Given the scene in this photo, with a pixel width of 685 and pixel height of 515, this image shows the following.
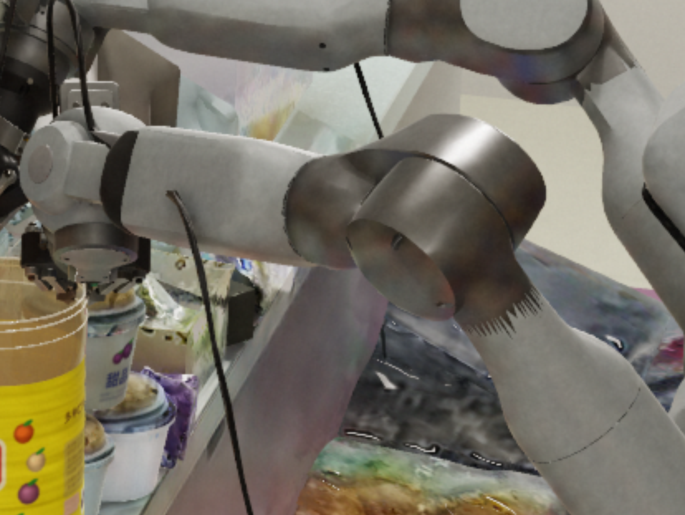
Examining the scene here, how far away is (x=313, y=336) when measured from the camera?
15.848 ft

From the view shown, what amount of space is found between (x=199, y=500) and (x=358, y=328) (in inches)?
30.34

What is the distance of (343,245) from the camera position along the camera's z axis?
326.2cm

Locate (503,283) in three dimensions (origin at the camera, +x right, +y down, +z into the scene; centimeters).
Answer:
(10.0, 1.6, 319.3)

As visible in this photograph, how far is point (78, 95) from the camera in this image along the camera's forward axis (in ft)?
11.72

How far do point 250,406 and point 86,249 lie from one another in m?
1.09

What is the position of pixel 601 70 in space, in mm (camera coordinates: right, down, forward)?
(191, -138, 3815)

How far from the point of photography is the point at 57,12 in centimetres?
384.0

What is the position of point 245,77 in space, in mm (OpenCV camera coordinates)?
(-89, -166, 4744)

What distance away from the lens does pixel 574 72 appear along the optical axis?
3.81m

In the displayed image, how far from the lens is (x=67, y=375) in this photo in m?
3.75

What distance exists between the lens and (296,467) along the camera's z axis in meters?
4.82

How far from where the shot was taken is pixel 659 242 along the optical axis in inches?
147.56

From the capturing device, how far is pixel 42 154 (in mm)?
3466
